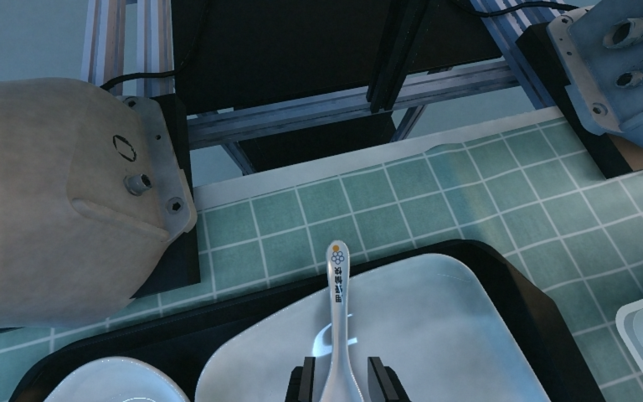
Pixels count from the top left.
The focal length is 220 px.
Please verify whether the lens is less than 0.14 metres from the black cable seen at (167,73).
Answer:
No.
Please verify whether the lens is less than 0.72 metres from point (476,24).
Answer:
Yes.
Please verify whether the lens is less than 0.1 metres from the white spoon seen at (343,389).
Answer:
No.
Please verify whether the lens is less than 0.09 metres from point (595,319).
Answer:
No.
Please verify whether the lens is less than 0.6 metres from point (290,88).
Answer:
Yes.
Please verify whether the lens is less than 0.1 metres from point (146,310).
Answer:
No.
